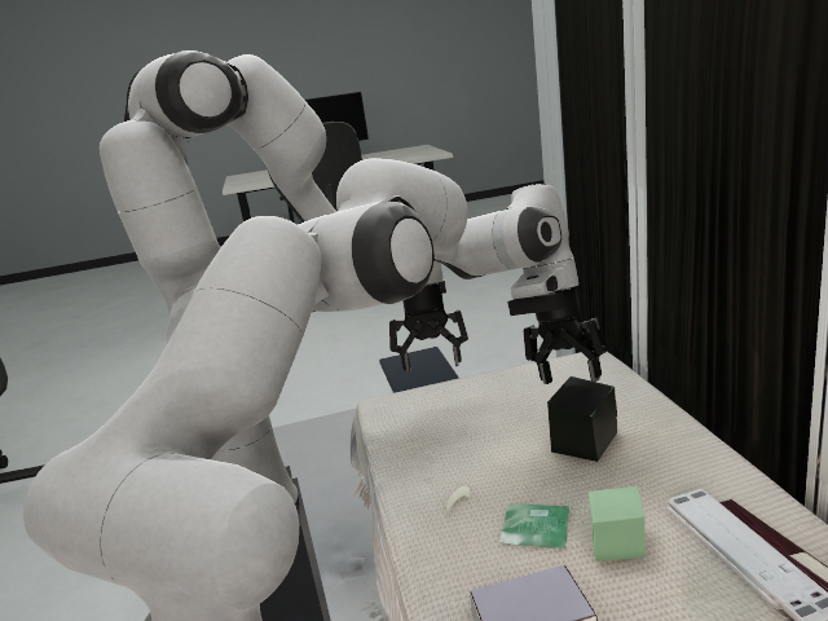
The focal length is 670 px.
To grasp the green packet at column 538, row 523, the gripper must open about 9 cm.
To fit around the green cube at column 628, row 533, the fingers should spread 7 cm.
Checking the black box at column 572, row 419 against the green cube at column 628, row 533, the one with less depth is the green cube.
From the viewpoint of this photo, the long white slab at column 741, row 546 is 90 cm away.
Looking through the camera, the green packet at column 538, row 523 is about 101 cm away.
